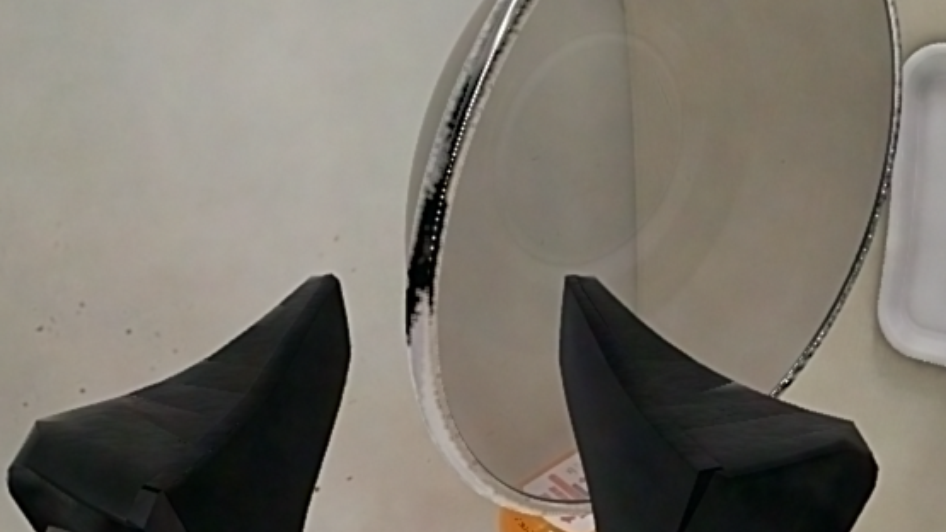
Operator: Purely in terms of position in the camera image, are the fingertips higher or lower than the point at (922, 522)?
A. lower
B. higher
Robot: B.
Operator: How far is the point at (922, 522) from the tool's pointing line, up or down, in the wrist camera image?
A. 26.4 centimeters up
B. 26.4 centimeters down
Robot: B.
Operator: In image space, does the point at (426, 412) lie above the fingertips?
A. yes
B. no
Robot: B.
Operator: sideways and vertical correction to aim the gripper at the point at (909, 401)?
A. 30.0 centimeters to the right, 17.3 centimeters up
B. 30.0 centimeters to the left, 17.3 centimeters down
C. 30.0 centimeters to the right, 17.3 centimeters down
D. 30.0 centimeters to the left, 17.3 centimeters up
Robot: C.
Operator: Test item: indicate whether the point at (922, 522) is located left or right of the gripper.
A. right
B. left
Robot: A.
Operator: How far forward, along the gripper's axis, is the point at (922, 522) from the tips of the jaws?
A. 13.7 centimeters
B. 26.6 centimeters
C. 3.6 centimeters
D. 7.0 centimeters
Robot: D.
